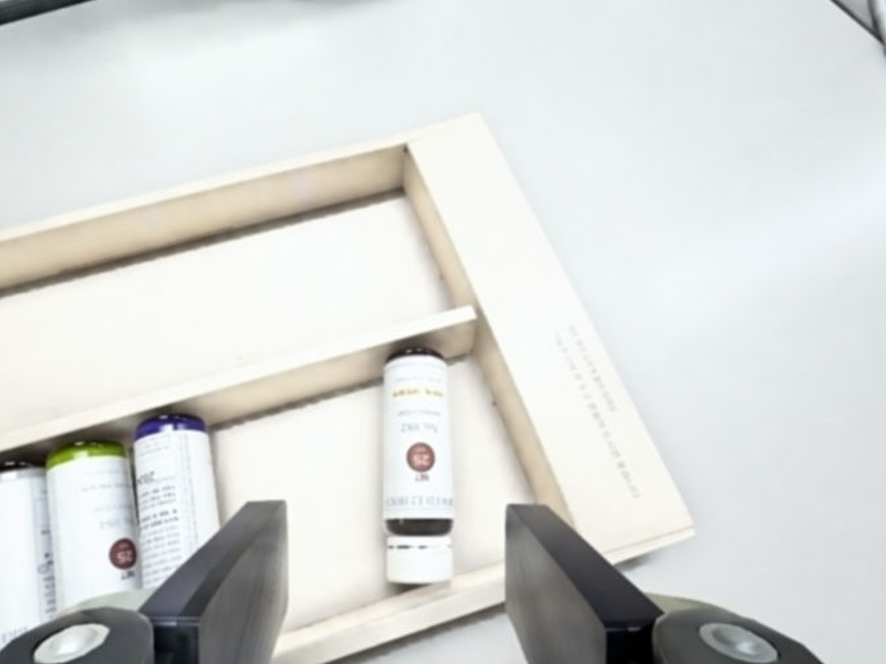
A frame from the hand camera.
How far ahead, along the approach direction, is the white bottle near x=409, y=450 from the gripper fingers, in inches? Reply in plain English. The gripper's remaining advance to be level with the white bottle near x=409, y=450 is 2.4 in.
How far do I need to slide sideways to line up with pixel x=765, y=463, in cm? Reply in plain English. Relative to the jaws, the side-to-side position of pixel x=765, y=463 is 14.4 cm right.
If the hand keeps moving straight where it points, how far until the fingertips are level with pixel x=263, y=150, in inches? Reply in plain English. Projected onto the approach axis, the distance from the fingertips to pixel x=263, y=150 comes to 5.9 in.
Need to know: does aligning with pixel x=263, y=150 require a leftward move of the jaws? Yep
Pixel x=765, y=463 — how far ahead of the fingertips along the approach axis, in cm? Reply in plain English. The forward offset of pixel x=765, y=463 from the gripper's fingertips along the gripper's axis is 8.6 cm.
